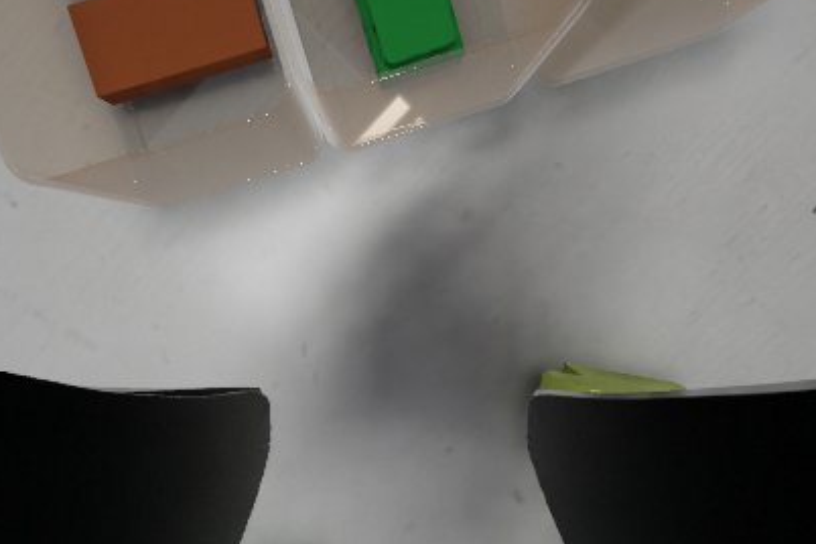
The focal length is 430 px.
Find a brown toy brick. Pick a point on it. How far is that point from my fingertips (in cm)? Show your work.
Where the fingertips would meet: at (391, 388), depth ~ 8.8 cm
Brown toy brick: at (181, 7), depth ~ 15.2 cm
Forward = object depth - fingertip depth = 15.2 - 8.8 = 6.4 cm
Right of the fingertips ~ -7.1 cm
Down from the fingertips ~ -12.0 cm
Distance = sqrt(forward**2 + right**2 + down**2) = sqrt(6.4**2 + (-7.1)**2 + (-12.0)**2) = 15.3 cm
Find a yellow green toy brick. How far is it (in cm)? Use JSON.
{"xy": [581, 372], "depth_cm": 17.0}
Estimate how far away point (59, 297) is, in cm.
18.1
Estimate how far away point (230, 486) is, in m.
0.069
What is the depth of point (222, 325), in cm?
18.2
